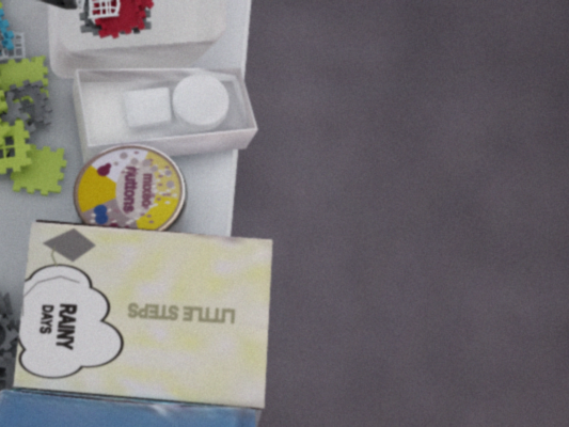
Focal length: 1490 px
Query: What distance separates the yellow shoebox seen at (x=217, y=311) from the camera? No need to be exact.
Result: Along the camera's viewing axis, the yellow shoebox seen at (x=217, y=311) is 1.4 m out.
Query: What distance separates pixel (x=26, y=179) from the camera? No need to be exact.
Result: Along the camera's viewing axis, pixel (x=26, y=179) is 1.5 m out.
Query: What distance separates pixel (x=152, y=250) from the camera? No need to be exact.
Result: Along the camera's viewing axis, pixel (x=152, y=250) is 1.4 m out.
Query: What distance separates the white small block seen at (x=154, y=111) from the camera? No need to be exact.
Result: Along the camera's viewing axis, the white small block seen at (x=154, y=111) is 1.5 m out.
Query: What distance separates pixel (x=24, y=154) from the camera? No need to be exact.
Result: Along the camera's viewing axis, pixel (x=24, y=154) is 1.5 m out.
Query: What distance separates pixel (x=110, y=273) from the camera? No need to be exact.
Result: Along the camera's viewing axis, pixel (x=110, y=273) is 1.4 m out.
